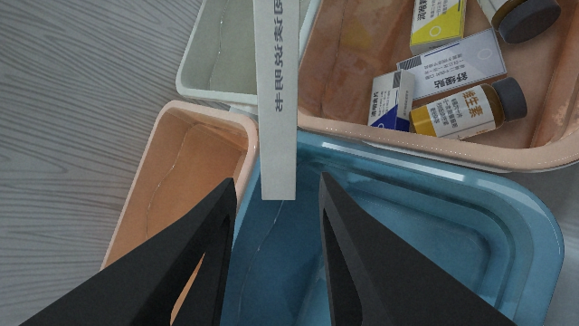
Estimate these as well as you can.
The depth of the white thin medicine box at [283, 81] is 4.3 inches.
The depth of the spot at pixel [326, 83] is 11.9 inches.
The depth of the spot at pixel [151, 263] is 2.3 inches.
The depth of the spot at pixel [396, 59] is 15.3 inches.
